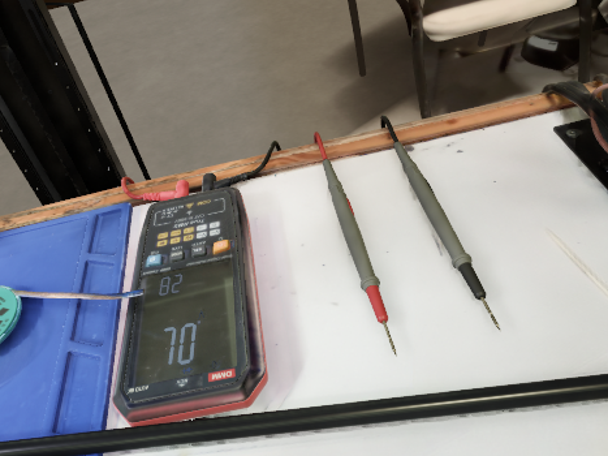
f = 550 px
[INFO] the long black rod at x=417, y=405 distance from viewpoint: 25 centimeters
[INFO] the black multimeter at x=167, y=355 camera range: 28 centimeters
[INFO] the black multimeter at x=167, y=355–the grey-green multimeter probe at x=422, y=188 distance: 17 centimeters
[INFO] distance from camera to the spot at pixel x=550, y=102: 39 centimeters
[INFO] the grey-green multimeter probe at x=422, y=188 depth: 34 centimeters
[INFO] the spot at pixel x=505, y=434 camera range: 25 centimeters
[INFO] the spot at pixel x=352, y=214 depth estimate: 34 centimeters
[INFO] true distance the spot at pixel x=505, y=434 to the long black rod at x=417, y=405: 4 centimeters
